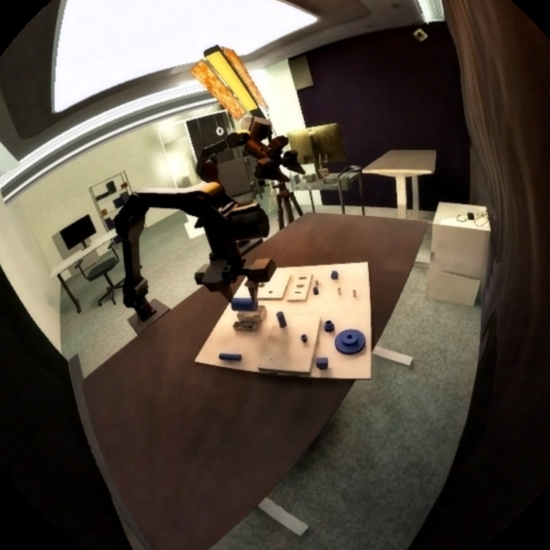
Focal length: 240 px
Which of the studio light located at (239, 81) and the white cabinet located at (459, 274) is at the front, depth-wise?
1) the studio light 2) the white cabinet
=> 1)
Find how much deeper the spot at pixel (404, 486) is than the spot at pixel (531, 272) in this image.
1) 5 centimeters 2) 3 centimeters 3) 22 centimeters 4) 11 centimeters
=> 3)
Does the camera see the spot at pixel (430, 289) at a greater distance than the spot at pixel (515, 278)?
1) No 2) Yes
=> 2)
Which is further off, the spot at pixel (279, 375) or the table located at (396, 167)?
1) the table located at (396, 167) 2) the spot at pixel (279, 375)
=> 1)
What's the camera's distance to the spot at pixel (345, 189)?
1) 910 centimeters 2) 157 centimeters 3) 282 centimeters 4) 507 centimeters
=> 2)
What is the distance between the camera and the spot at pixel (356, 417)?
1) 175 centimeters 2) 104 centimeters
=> 2)
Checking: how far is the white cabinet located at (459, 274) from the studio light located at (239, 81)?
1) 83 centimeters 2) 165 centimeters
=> 2)
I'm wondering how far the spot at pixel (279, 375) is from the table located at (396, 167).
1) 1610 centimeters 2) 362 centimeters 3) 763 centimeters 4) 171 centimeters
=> 4)
